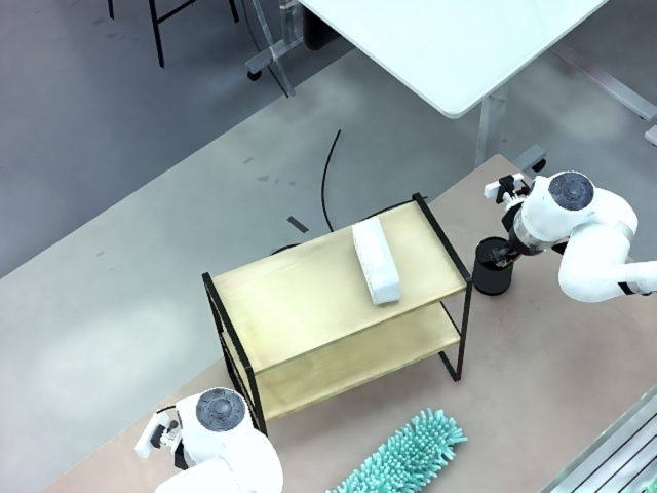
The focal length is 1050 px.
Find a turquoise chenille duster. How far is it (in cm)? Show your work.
Position in the image: (433, 435)
Endpoints: (386, 444), (424, 485)
Apparent span = sqrt((424 - 386)^2 + (485 - 444)^2) = 56 px
Real span ≈ 10.5 cm
Distance from the camera = focal length * real span / apparent span = 1050 * 10.5 / 56 = 196.9 cm
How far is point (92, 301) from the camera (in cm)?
317.4
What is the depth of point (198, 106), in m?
3.610
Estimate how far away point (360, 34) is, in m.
2.589
